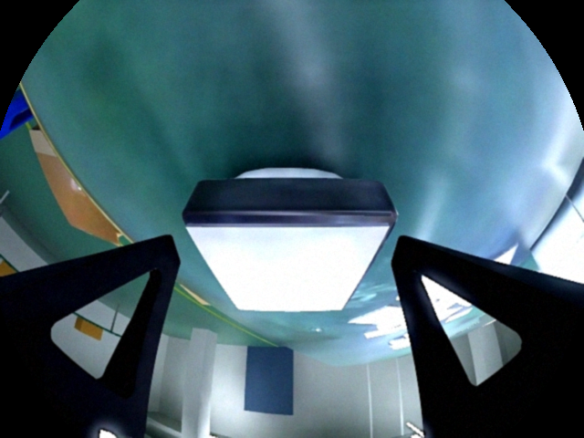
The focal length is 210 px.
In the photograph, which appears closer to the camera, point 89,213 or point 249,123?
point 249,123

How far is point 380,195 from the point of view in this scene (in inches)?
2.54

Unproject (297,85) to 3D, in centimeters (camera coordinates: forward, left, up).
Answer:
(6.4, -0.2, 4.7)

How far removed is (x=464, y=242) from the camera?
13.8cm

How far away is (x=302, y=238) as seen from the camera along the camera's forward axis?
0.217ft

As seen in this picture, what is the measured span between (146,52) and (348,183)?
9.2 cm

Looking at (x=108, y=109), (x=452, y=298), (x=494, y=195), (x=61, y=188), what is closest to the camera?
(x=108, y=109)

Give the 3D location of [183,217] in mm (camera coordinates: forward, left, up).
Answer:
(62, 35, 0)

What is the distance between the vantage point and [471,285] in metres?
0.035

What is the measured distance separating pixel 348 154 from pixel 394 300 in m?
0.219

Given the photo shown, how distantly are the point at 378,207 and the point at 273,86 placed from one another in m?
0.055

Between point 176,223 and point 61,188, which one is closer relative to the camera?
point 176,223

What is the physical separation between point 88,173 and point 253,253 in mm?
122

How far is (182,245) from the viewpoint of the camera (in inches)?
5.39

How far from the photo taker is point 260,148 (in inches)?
3.29

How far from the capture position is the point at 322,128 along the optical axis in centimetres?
7.7

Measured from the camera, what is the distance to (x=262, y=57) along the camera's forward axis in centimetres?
5.6
